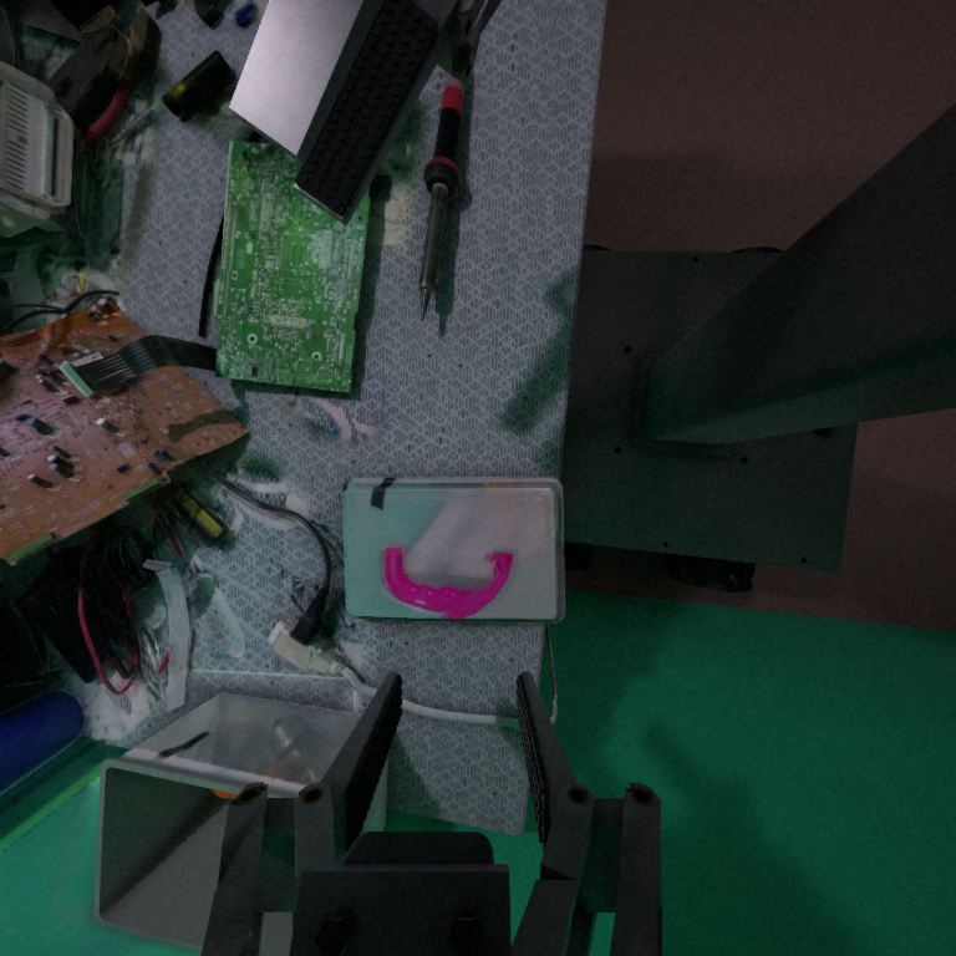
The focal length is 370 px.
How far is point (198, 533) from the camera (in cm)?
31.1
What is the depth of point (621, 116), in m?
0.973
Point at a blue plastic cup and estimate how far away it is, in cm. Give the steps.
Location: (28, 738)
Opposite edges: (11, 708), (48, 760)
Size in the image = sqrt((48 - 11)**2 + (760 - 708)**2) = 64 px
True size ~ 5.4 cm
Distance = focal length * true size / size in the image = 370 * 5.4 / 64 = 31.2 cm
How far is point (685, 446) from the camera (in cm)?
66.0
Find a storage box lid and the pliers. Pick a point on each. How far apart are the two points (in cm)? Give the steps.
Storage box lid: pixel (397, 527), depth ~ 27.7 cm
Pliers: pixel (137, 42), depth ~ 31.3 cm
Offset across the image ~ 46.9 cm
Depth offset = 31.3 - 27.7 = 3.6 cm
Straight-line distance = sqrt(offset across the image**2 + depth offset**2) = sqrt(46.9**2 + 3.6**2) = 47.0 cm
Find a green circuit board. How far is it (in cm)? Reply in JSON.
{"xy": [305, 335], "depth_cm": 29.2}
